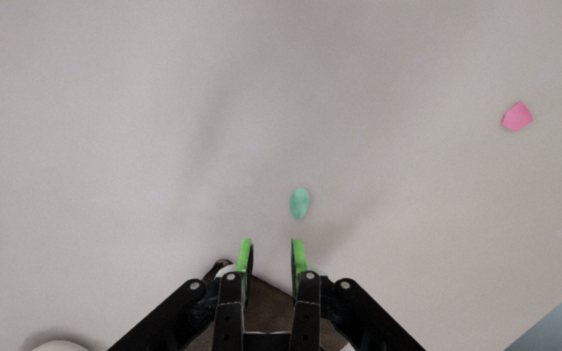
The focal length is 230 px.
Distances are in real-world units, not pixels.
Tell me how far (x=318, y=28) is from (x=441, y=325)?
1.012 feet

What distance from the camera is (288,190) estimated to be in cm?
20.2

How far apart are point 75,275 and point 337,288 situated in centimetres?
25.8

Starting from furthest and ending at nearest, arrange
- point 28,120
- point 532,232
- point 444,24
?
1. point 532,232
2. point 28,120
3. point 444,24

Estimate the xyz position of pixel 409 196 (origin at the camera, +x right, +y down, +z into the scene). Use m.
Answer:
(0.111, 0.019, 0.203)

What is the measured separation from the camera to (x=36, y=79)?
17.6cm

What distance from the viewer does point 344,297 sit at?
11.9 centimetres

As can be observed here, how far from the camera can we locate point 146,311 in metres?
0.244

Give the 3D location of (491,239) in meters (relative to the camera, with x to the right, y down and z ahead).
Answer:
(0.193, 0.058, 0.215)

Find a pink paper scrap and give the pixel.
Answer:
(512, 119)

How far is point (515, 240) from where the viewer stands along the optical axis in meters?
0.215

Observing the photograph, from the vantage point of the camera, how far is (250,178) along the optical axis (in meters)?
0.199

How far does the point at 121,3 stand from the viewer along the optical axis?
0.526 feet

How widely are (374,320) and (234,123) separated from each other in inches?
6.07

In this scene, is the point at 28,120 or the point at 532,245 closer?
the point at 28,120

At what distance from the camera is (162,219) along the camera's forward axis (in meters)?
0.211

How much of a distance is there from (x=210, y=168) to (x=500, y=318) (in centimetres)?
32.9

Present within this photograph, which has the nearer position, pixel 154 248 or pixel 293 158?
pixel 293 158

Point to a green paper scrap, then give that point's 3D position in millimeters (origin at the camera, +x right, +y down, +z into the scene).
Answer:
(298, 211), at (15, 32, 205)
